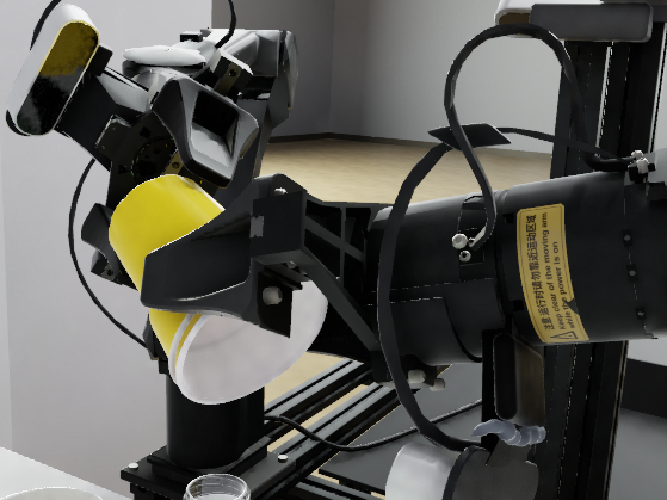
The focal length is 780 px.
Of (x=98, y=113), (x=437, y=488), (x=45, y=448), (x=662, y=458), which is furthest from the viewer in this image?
(x=45, y=448)

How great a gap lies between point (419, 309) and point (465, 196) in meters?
0.045

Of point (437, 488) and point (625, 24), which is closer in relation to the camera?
point (437, 488)

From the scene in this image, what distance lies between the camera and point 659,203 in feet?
0.761

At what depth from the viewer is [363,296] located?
273 millimetres

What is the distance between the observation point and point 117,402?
47.09 inches

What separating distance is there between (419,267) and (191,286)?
3.42 inches

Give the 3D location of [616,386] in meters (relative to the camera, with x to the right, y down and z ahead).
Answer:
(0.191, 0.092, 0.528)

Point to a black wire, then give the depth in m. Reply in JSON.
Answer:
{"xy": [322, 440], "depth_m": 0.833}

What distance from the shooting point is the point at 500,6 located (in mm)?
510

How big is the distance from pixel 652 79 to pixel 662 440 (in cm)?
58.3

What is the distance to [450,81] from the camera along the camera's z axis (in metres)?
0.238

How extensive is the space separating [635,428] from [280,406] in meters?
0.431

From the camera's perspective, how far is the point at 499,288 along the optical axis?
253 mm

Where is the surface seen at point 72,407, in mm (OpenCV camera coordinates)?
(-370, 223, 1116)

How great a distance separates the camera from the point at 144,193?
0.346m

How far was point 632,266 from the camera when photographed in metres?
0.233

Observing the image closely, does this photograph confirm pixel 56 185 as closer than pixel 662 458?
No
